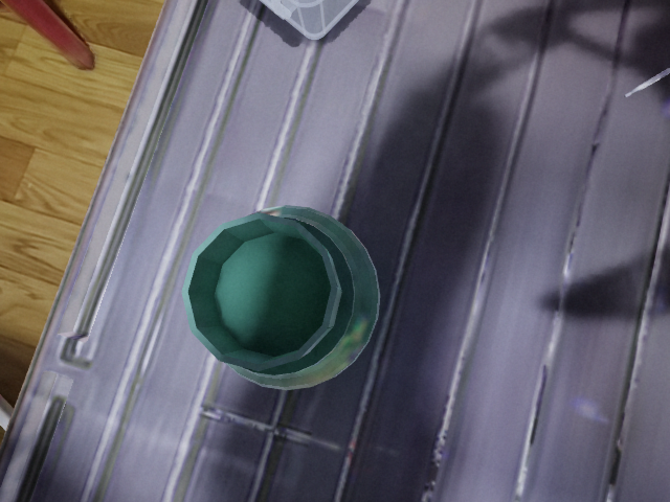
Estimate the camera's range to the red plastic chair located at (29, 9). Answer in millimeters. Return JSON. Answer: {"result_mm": 757}
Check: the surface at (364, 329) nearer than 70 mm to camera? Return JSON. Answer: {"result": false}
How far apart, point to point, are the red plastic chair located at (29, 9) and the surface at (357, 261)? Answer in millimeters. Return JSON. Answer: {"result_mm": 941}
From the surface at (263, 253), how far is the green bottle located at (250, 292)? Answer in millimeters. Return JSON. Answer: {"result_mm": 11}
